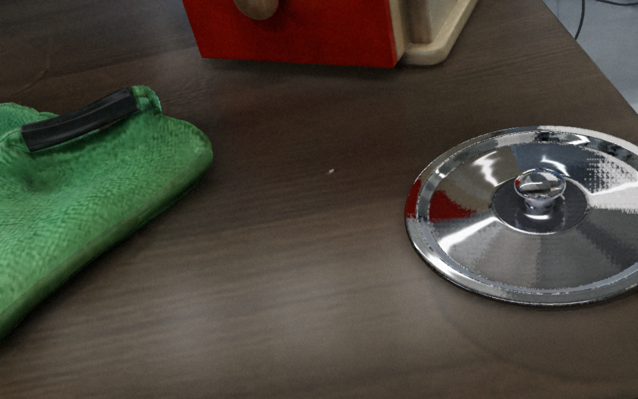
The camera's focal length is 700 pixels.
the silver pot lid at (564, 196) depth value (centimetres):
25
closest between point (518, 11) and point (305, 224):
point (305, 224)
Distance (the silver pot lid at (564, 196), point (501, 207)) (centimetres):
2
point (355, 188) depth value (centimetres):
29
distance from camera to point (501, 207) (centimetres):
26
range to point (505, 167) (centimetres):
28
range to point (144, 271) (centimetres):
27
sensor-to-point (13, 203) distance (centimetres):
29
